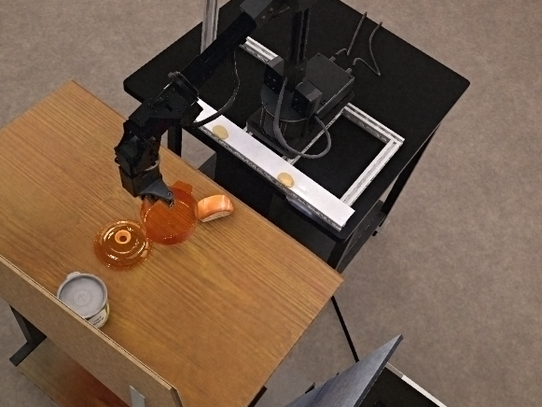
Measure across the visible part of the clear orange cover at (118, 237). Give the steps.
Physical size ≈ 8.3 cm
Opposite edges: (109, 222), (135, 267)
Apparent size = sqrt((135 - 109)^2 + (267 - 222)^2) = 52 px
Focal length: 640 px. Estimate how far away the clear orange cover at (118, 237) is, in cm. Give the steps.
Depth = focal length * physical size / apparent size = 640 * 8.3 / 52 = 102.2 cm
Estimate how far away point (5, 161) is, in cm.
102.9
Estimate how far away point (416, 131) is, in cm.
126.5
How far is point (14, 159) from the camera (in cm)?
103.4
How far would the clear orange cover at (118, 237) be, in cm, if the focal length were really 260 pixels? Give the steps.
Depth = focal length * physical size / apparent size = 260 * 8.3 / 52 = 41.5 cm
